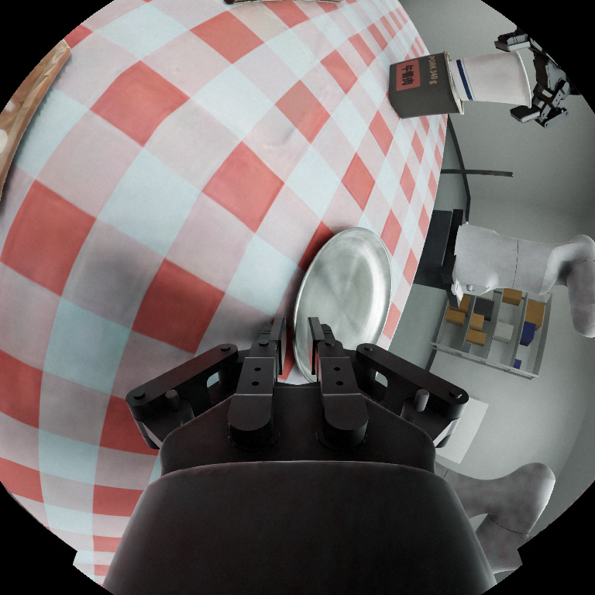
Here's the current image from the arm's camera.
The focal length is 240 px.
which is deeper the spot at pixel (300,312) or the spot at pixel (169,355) spot at pixel (300,312)
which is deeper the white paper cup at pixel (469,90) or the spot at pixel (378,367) white paper cup at pixel (469,90)
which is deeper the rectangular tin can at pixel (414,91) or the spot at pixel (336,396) rectangular tin can at pixel (414,91)
